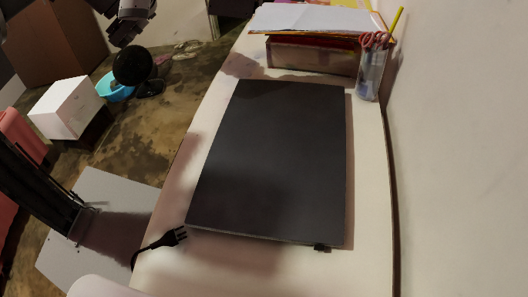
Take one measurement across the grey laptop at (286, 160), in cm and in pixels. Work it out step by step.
Physical size: about 24.2 cm
Endpoints: (208, 152), (346, 167)
Size in pixels = sqrt((346 - 208)^2 + (167 - 152)^2) = 139 px
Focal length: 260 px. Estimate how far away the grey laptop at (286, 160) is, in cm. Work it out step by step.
Depth = focal length * physical size / size in pixels = 260 * 24.2 / 139 = 45.3 cm
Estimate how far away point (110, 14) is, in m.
0.464
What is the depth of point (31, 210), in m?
0.588
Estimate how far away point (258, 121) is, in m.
0.489
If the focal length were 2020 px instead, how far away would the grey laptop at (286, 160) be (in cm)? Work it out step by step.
Depth = focal length * physical size / size in pixels = 2020 * 24.2 / 139 = 351.7 cm
